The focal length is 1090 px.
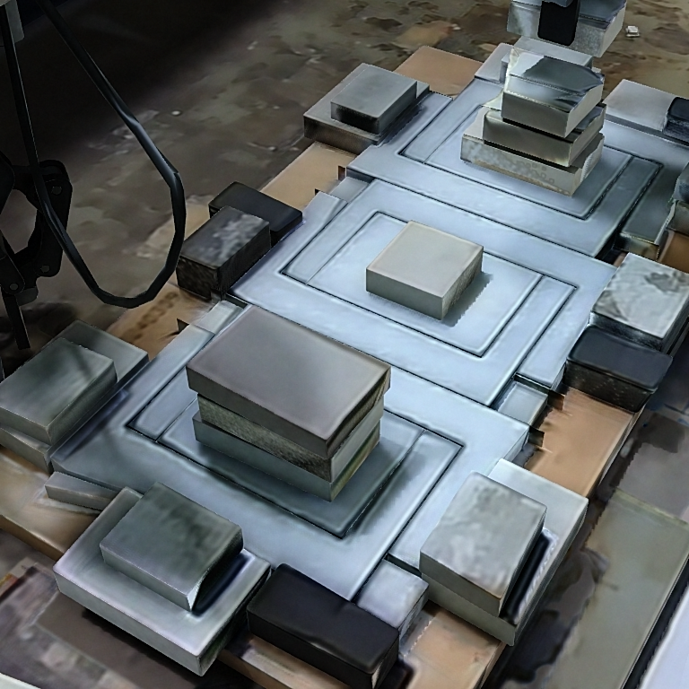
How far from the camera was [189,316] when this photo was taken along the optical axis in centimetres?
63.9

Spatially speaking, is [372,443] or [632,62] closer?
[372,443]

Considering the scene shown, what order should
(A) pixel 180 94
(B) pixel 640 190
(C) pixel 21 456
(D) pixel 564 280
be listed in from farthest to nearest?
(A) pixel 180 94 → (B) pixel 640 190 → (D) pixel 564 280 → (C) pixel 21 456

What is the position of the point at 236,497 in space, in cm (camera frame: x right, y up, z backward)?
(-5.3, -7.4, -52.9)

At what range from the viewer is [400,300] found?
62.2 centimetres

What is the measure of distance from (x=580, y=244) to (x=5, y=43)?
0.348m

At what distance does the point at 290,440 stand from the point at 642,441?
0.205 m

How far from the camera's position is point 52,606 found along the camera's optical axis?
52.1 centimetres

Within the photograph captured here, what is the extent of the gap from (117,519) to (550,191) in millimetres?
352

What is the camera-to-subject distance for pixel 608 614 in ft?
1.689

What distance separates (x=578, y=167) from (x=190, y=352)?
0.893 feet

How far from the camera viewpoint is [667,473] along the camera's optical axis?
1.883 feet

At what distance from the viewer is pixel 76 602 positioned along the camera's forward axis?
523 millimetres

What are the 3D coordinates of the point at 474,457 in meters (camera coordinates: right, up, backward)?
(0.065, -0.056, -0.545)

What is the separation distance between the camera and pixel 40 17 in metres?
0.926

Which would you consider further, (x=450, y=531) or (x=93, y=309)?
(x=93, y=309)

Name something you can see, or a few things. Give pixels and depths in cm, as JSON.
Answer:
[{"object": "grey block", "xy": [255, 361], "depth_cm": 52.1}]

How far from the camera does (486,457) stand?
0.544 metres
